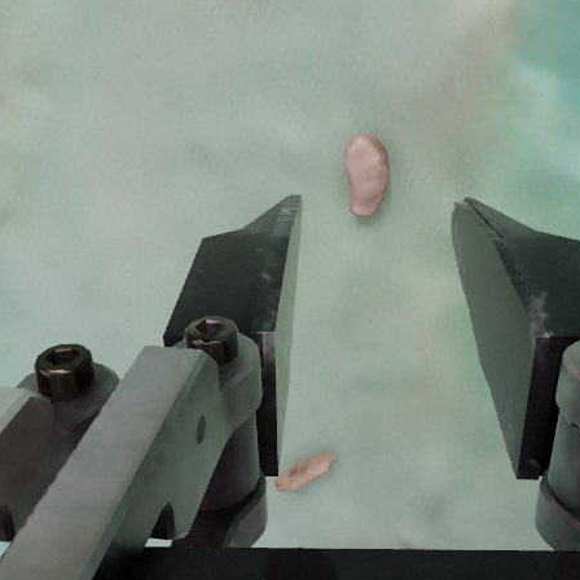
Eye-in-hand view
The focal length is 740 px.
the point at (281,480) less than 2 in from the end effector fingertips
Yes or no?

no

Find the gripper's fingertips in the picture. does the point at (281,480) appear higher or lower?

lower

